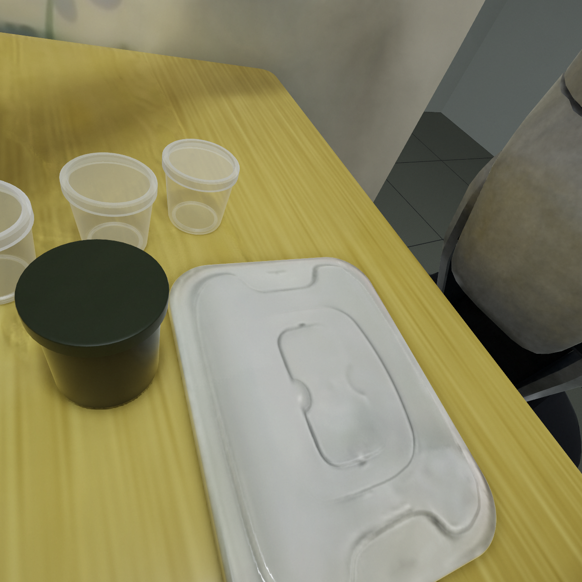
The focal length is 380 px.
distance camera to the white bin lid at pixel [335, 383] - 25 cm
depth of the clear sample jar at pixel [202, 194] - 28 cm
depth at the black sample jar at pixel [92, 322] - 16 cm
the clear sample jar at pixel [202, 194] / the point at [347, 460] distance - 20 cm
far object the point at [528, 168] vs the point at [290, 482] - The point at [528, 168]
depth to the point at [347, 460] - 22 cm
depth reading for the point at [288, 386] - 24 cm
